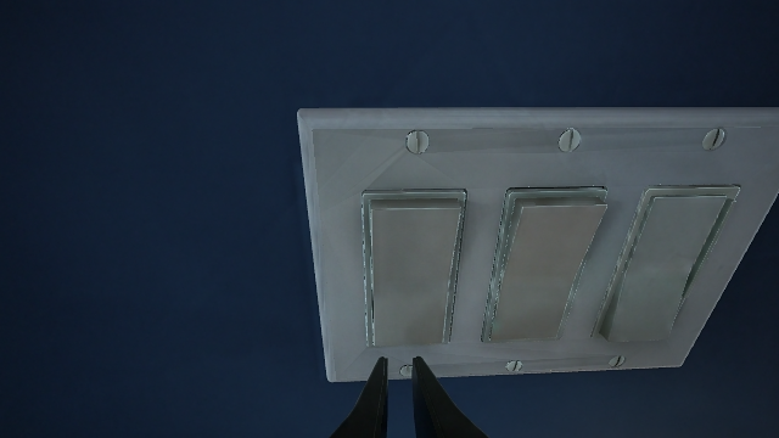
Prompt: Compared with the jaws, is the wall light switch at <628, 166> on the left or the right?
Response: Right.

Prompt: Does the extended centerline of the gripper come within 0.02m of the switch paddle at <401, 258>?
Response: Nope.

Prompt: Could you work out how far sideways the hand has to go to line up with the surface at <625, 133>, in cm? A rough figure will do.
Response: Right 7cm.

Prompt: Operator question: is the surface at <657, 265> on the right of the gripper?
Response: Yep.

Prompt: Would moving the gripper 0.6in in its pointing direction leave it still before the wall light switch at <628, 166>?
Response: Yep.

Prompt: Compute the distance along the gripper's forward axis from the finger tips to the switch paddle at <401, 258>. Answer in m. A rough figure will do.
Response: Approximately 0.02m.

